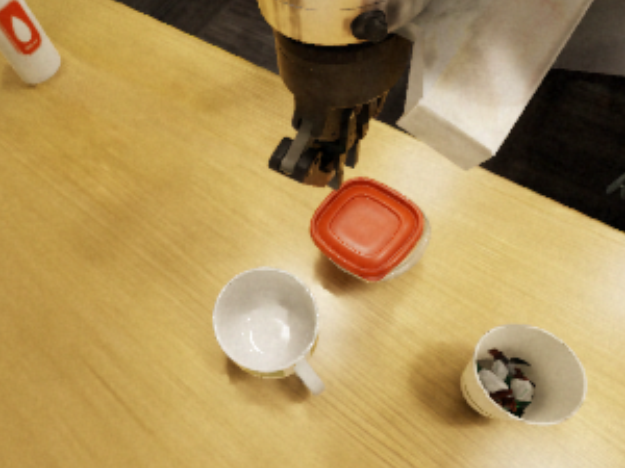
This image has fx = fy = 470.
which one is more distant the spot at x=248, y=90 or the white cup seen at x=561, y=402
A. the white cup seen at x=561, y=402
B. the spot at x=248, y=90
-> B.
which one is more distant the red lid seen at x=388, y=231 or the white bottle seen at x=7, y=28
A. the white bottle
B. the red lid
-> A.
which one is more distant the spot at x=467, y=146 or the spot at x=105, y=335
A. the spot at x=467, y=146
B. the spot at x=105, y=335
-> B.
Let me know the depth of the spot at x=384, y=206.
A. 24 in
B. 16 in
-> A.
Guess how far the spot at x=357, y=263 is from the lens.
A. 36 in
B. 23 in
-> B.
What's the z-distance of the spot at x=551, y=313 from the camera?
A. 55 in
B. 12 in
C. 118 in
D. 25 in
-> D.
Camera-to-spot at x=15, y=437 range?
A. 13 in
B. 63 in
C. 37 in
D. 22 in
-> D.
